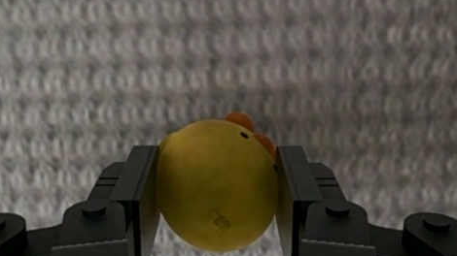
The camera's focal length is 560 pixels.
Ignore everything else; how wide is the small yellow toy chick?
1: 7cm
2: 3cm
2
